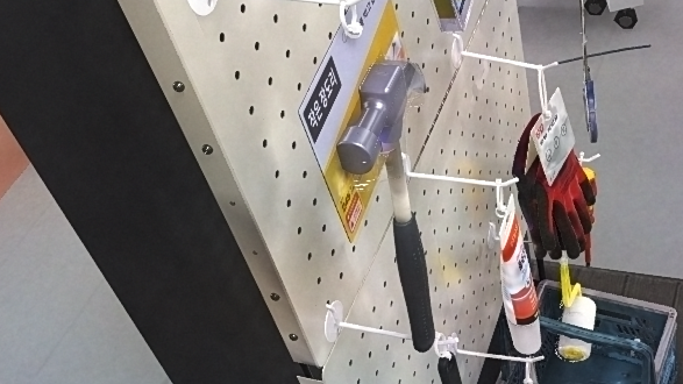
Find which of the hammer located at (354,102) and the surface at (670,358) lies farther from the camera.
The surface at (670,358).

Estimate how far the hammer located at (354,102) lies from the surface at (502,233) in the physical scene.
362 mm.

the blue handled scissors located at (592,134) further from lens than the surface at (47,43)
Yes.

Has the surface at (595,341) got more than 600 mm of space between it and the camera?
Yes.

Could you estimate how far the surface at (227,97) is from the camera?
575 mm.

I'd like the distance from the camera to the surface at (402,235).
624 mm.

